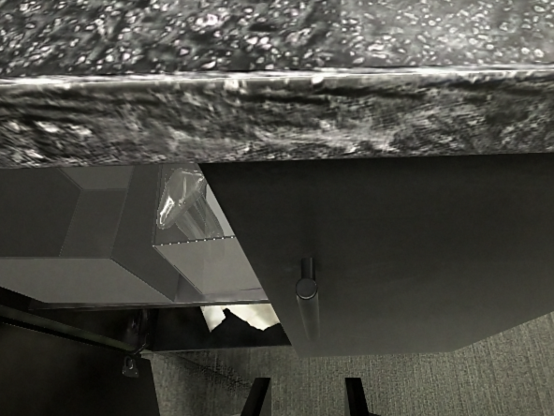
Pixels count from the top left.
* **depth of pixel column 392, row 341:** 59 cm
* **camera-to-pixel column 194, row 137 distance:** 11 cm
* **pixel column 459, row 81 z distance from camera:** 9 cm
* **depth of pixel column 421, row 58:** 9 cm
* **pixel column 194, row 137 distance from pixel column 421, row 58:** 6 cm
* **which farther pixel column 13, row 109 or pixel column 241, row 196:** Pixel column 241, row 196
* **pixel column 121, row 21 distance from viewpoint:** 10 cm
